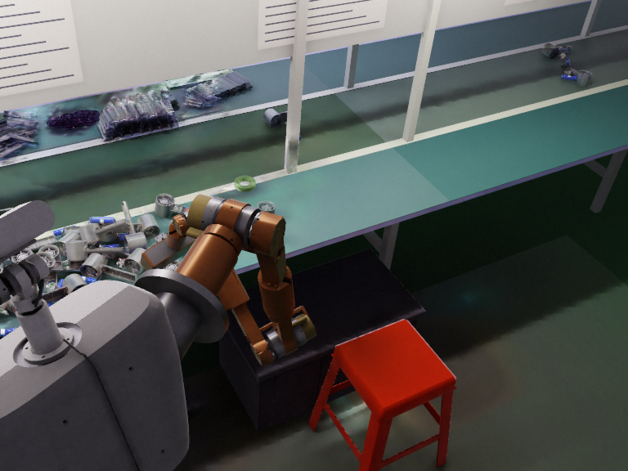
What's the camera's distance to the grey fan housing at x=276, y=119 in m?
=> About 2.45 m.
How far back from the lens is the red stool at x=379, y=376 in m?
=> 2.06 m, roughly.
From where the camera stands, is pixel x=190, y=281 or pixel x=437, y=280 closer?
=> It's pixel x=190, y=281.
